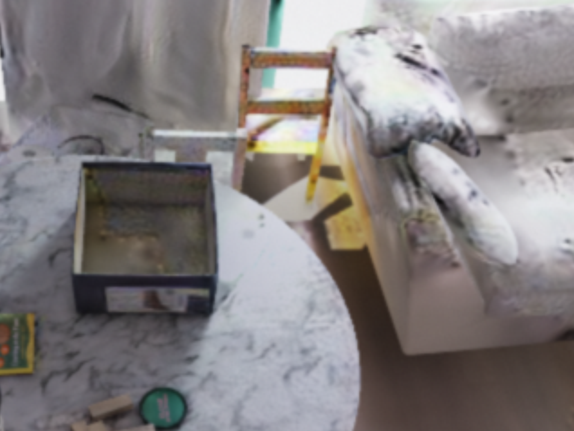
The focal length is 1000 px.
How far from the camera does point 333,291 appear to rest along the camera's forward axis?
2009 millimetres

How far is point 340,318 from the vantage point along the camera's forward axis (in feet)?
6.442

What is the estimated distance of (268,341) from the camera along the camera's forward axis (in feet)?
6.247

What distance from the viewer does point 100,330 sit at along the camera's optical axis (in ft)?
6.158

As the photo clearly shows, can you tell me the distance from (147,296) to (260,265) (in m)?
0.270

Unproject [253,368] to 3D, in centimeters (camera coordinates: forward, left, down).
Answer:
(185.7, 6.3, 28.7)

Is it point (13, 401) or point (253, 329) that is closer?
point (13, 401)

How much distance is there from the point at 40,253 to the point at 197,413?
48.7 cm

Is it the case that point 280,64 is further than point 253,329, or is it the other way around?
point 280,64

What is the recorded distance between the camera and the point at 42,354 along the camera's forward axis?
5.990 ft

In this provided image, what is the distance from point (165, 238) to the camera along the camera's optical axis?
6.730ft

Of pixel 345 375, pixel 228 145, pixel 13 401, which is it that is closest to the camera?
pixel 13 401

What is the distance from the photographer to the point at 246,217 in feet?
6.970

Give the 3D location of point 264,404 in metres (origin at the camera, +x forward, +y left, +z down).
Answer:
(1.805, 0.041, 0.344)

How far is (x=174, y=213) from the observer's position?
2.103 metres

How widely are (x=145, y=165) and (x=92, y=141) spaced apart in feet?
3.921

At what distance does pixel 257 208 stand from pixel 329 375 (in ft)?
1.466
